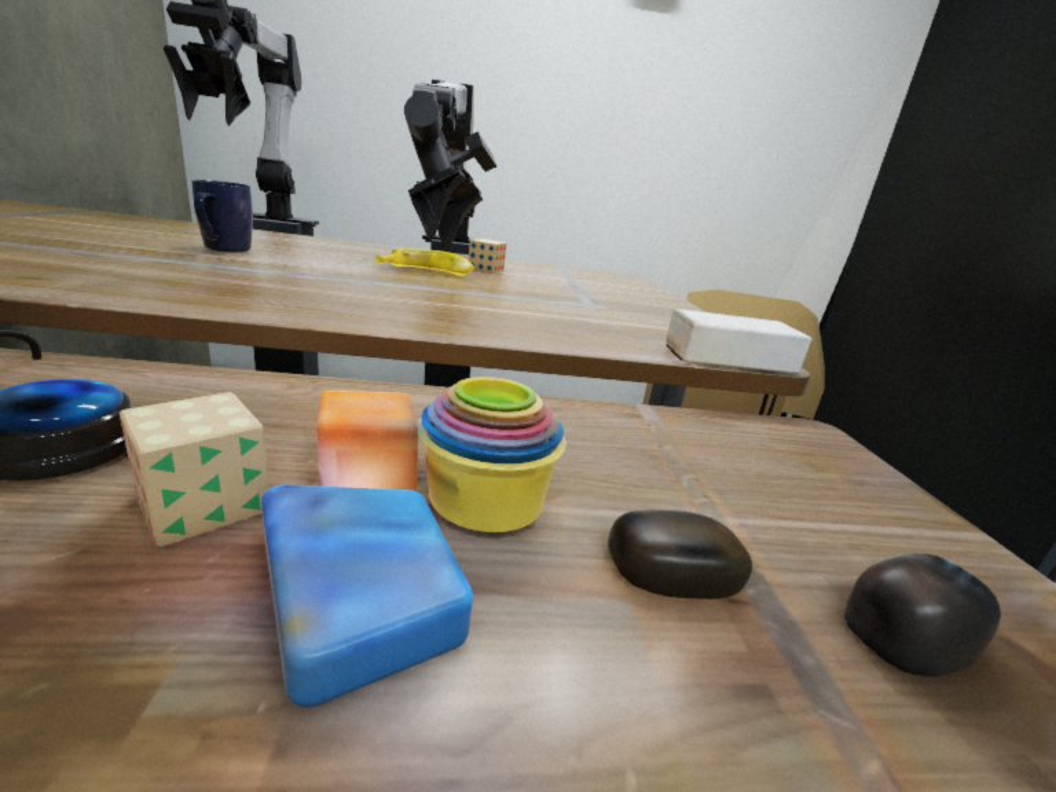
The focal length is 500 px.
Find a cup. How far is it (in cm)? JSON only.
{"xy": [217, 212], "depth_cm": 79.5}
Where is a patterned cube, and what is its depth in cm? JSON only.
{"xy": [204, 472], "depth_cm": 26.2}
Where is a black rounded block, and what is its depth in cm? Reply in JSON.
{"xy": [666, 538], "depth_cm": 27.5}
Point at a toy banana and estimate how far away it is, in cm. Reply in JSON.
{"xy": [399, 257], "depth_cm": 89.6}
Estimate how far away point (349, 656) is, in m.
0.190
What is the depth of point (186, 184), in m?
1.798
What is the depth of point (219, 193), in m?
0.785
